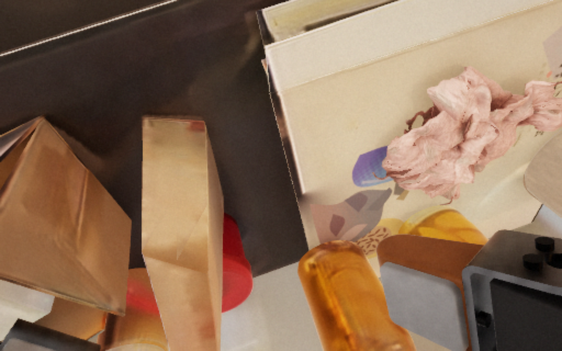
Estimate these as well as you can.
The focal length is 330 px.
[INFO] nearer the camera, the tall narrow cardboard box located at (x=187, y=309) or the pink cloth located at (x=459, y=148): the tall narrow cardboard box
[INFO] point (x=371, y=123) camera depth: 0.246 m
[INFO] viewer distance to point (x=208, y=338): 0.208 m
